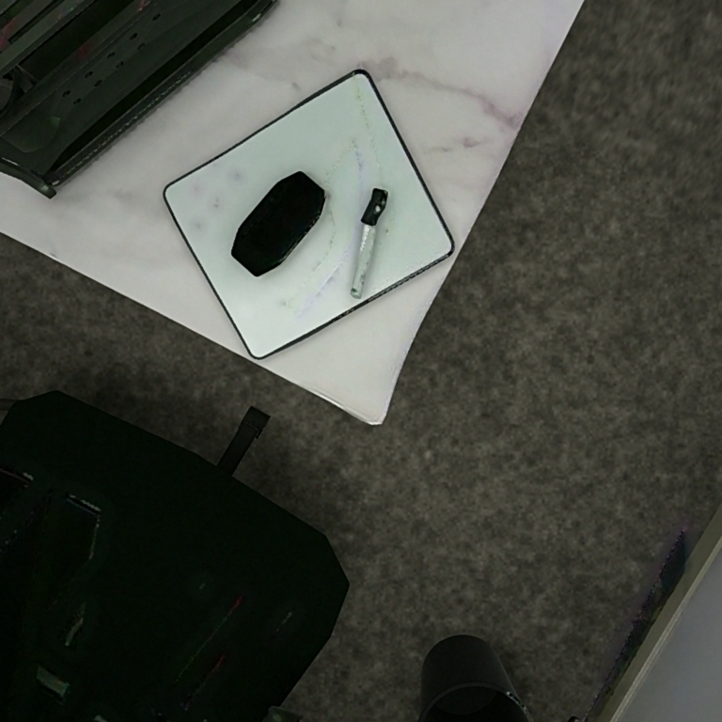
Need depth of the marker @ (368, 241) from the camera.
837 mm
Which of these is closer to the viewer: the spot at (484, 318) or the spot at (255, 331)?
the spot at (255, 331)
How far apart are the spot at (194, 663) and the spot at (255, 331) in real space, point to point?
570 mm
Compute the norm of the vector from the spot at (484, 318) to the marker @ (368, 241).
772 mm
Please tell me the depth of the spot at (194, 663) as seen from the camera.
1151 mm
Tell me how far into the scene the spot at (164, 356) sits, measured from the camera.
1574 mm
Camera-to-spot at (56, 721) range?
1157 mm
